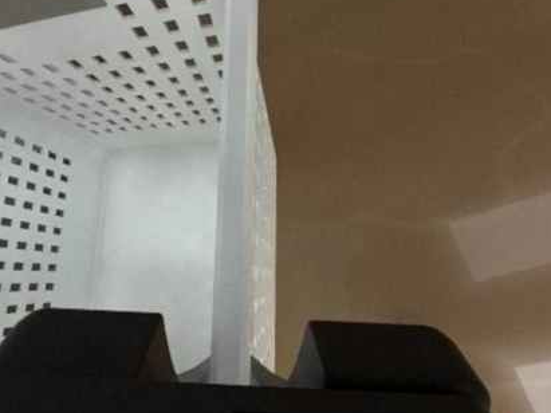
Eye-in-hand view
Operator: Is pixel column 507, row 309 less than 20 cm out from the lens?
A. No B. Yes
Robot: A
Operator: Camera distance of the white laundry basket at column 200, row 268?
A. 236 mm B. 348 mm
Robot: B
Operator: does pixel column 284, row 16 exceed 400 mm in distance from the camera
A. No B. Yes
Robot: B
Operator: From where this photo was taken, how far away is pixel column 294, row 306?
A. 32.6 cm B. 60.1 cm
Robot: B
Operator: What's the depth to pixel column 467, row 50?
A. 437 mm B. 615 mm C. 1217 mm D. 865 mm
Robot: B
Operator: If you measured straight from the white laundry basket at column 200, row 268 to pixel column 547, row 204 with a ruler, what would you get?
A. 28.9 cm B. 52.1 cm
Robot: B
